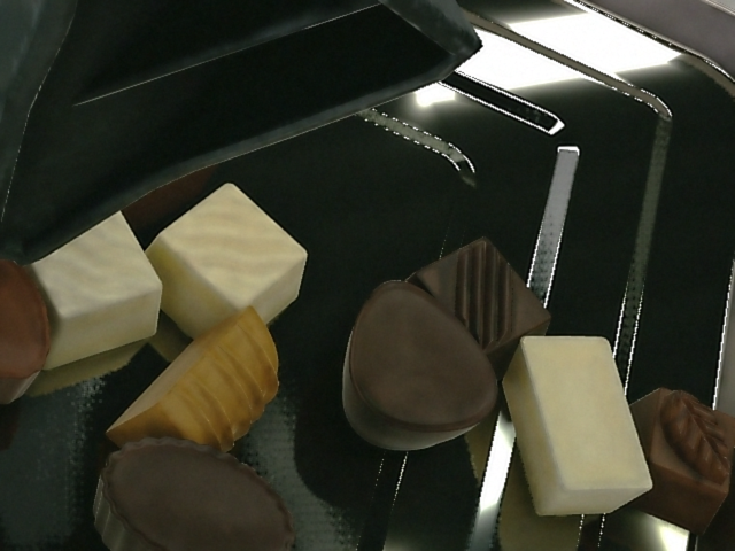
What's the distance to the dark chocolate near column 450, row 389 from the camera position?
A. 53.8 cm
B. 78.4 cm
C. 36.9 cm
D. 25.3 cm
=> C
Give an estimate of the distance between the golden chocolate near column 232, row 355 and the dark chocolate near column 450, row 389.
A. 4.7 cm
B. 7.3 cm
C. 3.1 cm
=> A
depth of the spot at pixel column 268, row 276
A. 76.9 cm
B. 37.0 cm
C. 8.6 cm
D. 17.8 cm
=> B
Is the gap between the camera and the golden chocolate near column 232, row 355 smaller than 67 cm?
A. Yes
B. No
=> A
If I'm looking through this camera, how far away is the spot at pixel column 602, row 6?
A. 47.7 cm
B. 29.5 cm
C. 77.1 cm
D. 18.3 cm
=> A
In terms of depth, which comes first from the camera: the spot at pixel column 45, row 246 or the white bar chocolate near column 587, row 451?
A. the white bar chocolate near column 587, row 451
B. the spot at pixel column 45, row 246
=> B
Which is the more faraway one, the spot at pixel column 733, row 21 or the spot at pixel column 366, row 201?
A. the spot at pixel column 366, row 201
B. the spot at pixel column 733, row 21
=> B
